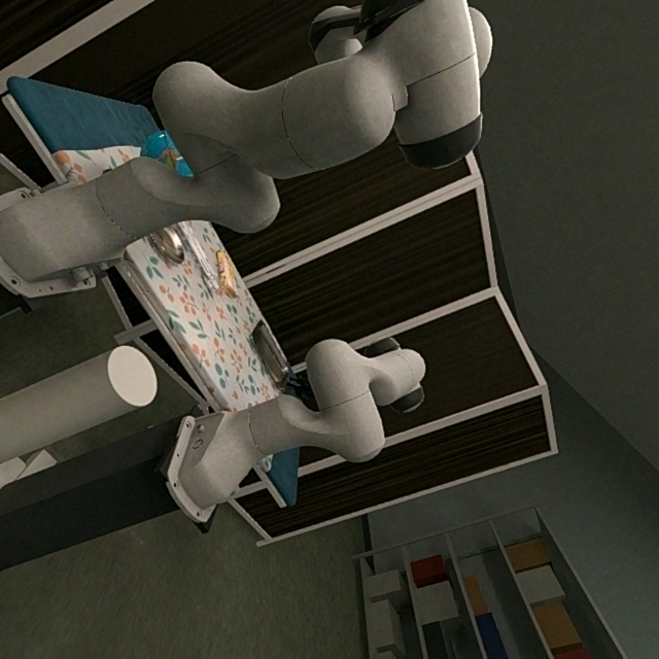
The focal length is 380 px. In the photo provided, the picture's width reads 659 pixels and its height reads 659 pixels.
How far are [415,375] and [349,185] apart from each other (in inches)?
37.72

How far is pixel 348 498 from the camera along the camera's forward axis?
204.5 centimetres

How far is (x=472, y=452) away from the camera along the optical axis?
1.91m

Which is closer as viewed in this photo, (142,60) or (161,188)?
(161,188)

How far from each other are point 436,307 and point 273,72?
3.996 feet

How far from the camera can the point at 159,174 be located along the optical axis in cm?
58.3

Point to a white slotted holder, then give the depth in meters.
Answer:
(184, 236), 1.127 meters

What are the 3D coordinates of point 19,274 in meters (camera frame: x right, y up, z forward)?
(-0.450, 0.080, 0.544)

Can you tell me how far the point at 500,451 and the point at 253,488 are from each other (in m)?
1.28

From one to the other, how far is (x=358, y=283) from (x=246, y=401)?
0.82 metres

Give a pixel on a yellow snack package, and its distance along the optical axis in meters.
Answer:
(227, 275), 1.303 meters

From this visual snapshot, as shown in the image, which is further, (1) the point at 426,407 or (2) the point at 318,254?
(1) the point at 426,407

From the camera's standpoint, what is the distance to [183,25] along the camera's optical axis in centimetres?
124.2

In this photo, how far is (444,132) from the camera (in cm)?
44.1

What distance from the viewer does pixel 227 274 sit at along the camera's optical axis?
130.6cm

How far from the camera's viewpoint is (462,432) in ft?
6.00

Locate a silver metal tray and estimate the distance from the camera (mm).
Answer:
(278,371), 1488 mm

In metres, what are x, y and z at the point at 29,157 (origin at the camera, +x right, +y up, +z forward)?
(-1.157, 0.665, 1.446)

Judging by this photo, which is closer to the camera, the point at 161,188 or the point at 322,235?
the point at 161,188

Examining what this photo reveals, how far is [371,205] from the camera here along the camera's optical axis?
1.54 meters
